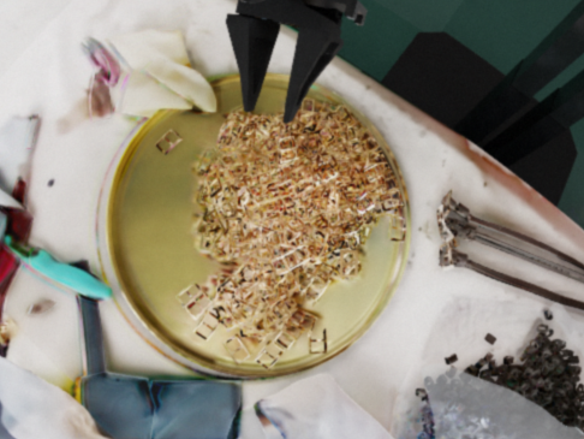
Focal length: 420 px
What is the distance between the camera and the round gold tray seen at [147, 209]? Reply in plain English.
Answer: The distance between the lens and the round gold tray seen at [147, 209] is 45.0cm.
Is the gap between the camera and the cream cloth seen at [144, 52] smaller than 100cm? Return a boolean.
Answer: true
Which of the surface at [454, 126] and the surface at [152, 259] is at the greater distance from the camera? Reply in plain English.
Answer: Checking the surface at [454, 126] against the surface at [152, 259], the farther from the camera turns out to be the surface at [454, 126].
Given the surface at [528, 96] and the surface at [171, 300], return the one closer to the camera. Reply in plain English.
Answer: In this photo, of the surface at [528, 96] and the surface at [171, 300], the one closer to the camera is the surface at [171, 300].
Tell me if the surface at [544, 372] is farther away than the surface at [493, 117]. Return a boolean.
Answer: false
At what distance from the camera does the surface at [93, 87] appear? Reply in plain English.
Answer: Seen from the camera, the surface at [93, 87] lies at a depth of 47.3cm.
